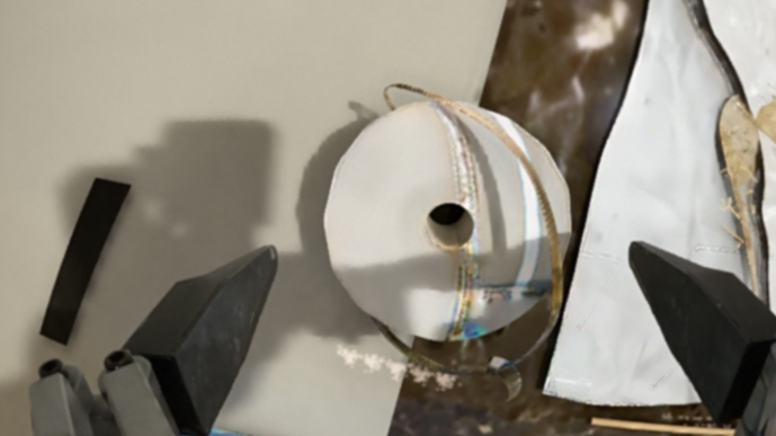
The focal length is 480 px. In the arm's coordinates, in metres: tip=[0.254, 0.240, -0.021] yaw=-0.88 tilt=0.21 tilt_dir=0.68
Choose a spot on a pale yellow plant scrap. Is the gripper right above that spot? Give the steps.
Pale yellow plant scrap: at (775, 113)
Where the gripper would land: (447, 208)
Gap right in the image ≈ 0.146 m
Gap up in the image ≈ 0.045 m
Image right, in the arm's axes = (cos(yaw), sin(yaw)) = (cos(-0.88), sin(-0.88)) = (0.637, -0.771)
Image up, in the arm's axes = (-sin(yaw), cos(yaw)) = (0.771, 0.637)
Move = gap right · image right + gap up · image up = 0.146 · (0.637, -0.771) + 0.045 · (0.771, 0.637) = (0.128, -0.084) m
New position = tip + move = (0.254, 0.240) + (0.128, -0.084) = (0.382, 0.156) m
Length of the move = √(0.128² + (-0.084)²) = 0.153 m
Lined up (within 0.02 m)? 0.153 ≥ 0.02, so no
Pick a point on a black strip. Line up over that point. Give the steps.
Black strip: at (82, 264)
Where the gripper would land: (447, 208)
Gap right in the image ≈ -0.178 m
Gap up in the image ≈ -0.022 m
Image right, in the arm's axes = (cos(yaw), sin(yaw)) = (cos(-0.88), sin(-0.88)) = (0.637, -0.771)
Image up, in the arm's axes = (-sin(yaw), cos(yaw)) = (0.771, 0.637)
Move = gap right · image right + gap up · image up = -0.178 · (0.637, -0.771) + (-0.022) · (0.771, 0.637) = (-0.130, 0.123) m
New position = tip + move = (0.254, 0.240) + (-0.130, 0.123) = (0.124, 0.363) m
Length of the move = √((-0.130)² + 0.123²) = 0.179 m
Already lined up (within 0.02 m)? 0.179 ≥ 0.02, so no
